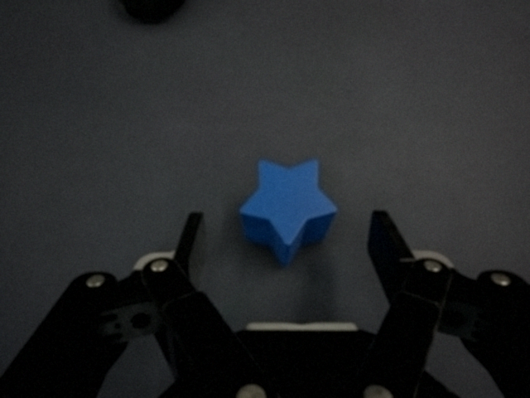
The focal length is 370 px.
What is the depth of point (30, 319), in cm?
18.7
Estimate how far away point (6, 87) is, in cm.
24.7
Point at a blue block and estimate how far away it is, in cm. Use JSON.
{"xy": [279, 202], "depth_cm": 16.6}
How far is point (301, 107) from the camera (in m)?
0.237
